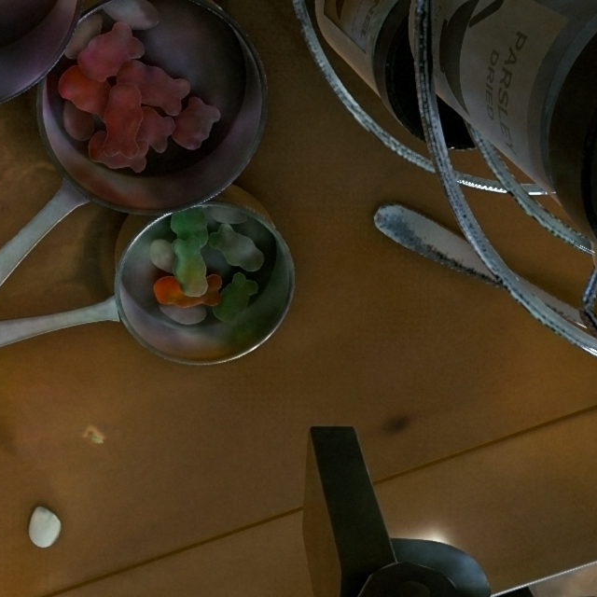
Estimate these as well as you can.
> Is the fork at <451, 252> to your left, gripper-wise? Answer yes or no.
no
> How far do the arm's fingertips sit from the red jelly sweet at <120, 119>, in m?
0.202m
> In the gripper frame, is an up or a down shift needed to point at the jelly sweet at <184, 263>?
down
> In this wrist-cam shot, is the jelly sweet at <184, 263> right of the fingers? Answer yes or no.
yes
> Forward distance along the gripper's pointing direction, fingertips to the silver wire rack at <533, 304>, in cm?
5.5cm
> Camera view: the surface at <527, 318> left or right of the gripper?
right
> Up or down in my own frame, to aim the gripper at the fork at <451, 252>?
down
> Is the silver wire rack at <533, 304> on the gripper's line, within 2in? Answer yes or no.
no
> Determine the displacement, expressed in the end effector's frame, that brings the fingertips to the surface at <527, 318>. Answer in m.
0.155m to the right, 0.087m down and 0.235m forward
